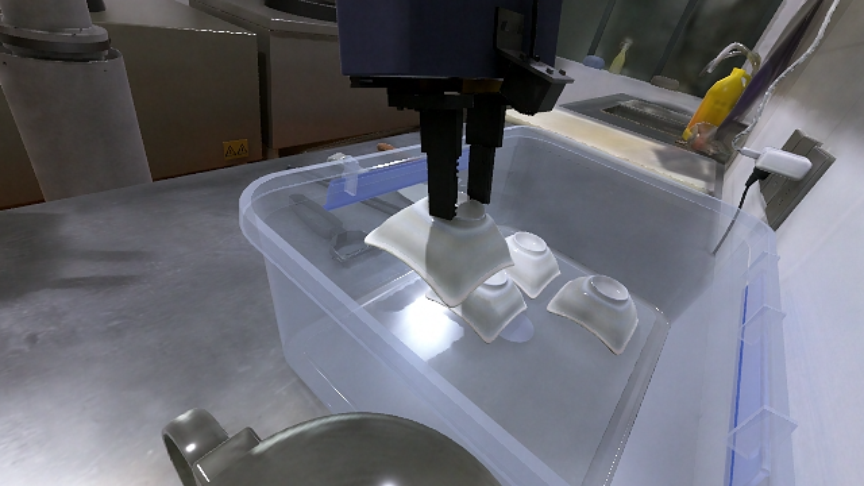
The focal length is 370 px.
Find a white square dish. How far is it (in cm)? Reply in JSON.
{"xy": [436, 242], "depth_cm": 22.4}
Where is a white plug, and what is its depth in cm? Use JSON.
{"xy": [795, 170], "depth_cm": 40.8}
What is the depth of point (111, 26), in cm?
128.7
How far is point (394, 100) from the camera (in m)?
0.189
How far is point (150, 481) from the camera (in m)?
0.208
